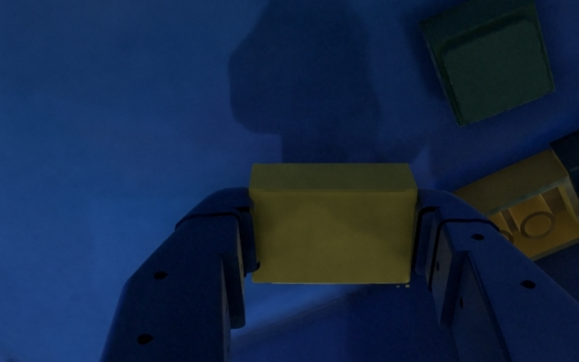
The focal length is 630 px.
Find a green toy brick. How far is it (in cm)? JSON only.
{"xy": [476, 58], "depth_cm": 9.4}
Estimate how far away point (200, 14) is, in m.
0.102
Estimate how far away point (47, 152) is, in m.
0.116
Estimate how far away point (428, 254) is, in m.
0.091
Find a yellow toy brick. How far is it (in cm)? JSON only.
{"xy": [336, 242], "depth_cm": 9.3}
